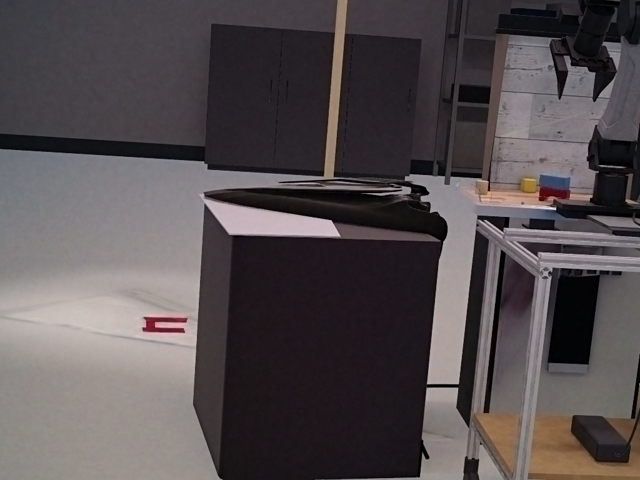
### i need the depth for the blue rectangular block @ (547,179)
2.25 m.

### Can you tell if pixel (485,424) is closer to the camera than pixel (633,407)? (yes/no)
Yes.

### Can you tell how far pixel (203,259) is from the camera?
2.28 m.

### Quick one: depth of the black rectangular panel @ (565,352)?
2.24 m.

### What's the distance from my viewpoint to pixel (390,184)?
2.23 m.

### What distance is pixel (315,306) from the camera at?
1.96 m.

